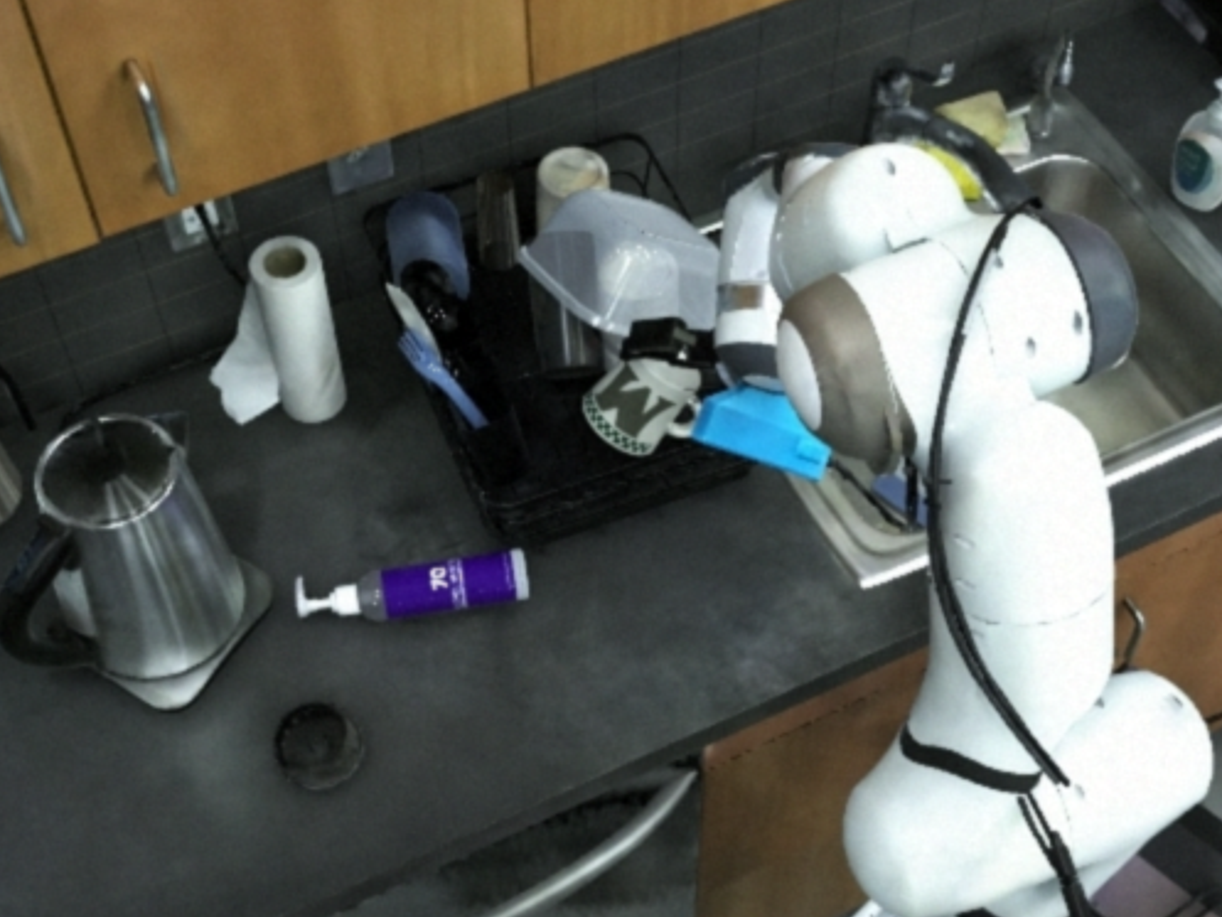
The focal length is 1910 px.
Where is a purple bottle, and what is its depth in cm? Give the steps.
Location: (458, 583)
Edge pixels: (356, 598), (525, 573)
Apparent size = √((525 - 356)² + (598 - 573)²) = 171 px
Real size ≈ 15.6 cm
Distance from the camera = focal length · real size / apparent size = 1910 · 15.6 / 171 = 174.2 cm
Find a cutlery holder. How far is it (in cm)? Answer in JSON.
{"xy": [495, 456], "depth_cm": 176.4}
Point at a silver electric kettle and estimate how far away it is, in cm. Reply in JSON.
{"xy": [111, 515], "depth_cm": 156.3}
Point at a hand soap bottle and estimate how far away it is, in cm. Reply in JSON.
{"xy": [1198, 161], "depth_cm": 202.4}
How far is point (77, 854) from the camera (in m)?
1.644
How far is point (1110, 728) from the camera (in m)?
1.224
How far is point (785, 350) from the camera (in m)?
1.111
